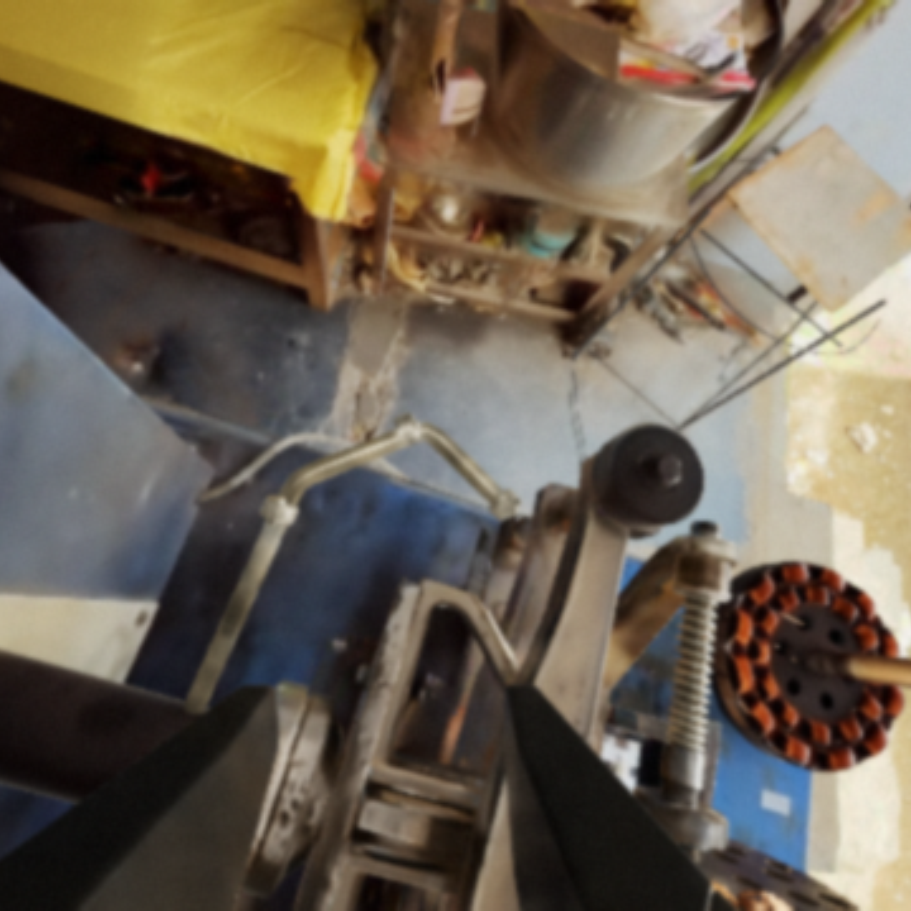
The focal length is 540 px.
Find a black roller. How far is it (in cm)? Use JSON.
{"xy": [636, 497], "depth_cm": 17.4}
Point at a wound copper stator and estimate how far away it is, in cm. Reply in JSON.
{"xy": [826, 694], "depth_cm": 35.8}
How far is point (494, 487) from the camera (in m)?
0.190
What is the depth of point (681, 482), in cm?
17.8
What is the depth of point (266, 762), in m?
0.071
